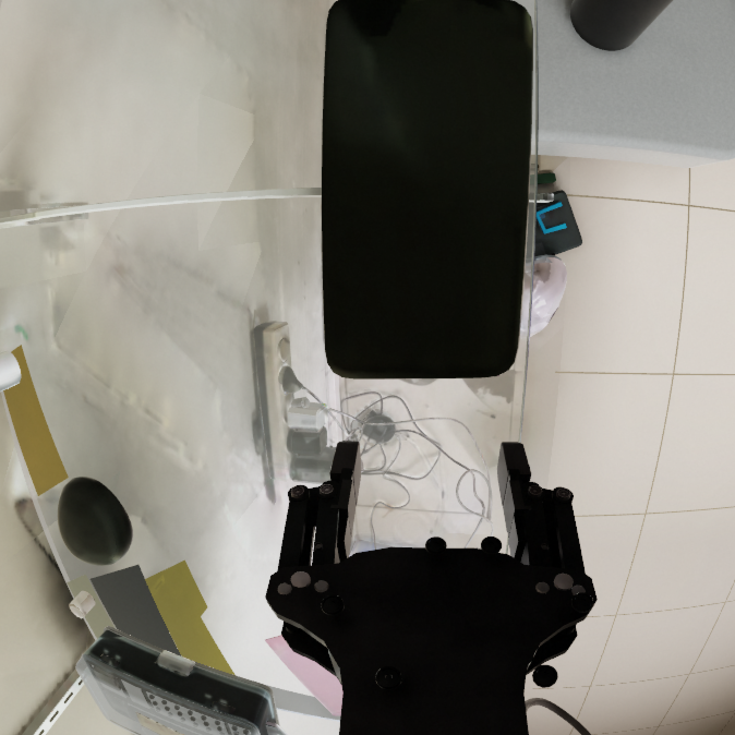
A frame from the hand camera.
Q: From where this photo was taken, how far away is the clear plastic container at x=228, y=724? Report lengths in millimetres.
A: The depth of the clear plastic container at x=228, y=724 is 271 mm.
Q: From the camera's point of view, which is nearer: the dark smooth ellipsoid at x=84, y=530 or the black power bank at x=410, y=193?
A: Looking at the dark smooth ellipsoid at x=84, y=530 and the black power bank at x=410, y=193, what sits nearer the lens is the black power bank.
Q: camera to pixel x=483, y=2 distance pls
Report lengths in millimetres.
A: Along the camera's viewing axis, pixel x=483, y=2 is 144 mm out.
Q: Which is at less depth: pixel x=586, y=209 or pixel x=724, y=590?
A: Of pixel x=586, y=209 and pixel x=724, y=590, the lower depth value goes to pixel x=586, y=209.
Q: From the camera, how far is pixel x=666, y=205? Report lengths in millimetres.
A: The distance between the lens and pixel x=666, y=205 is 890 mm.
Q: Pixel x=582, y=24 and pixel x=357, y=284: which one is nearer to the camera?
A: Of the two, pixel x=582, y=24 and pixel x=357, y=284, the one nearest the camera is pixel x=357, y=284.
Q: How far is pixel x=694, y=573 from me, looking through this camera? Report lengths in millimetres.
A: By my estimate, pixel x=694, y=573 is 1151 mm from the camera.
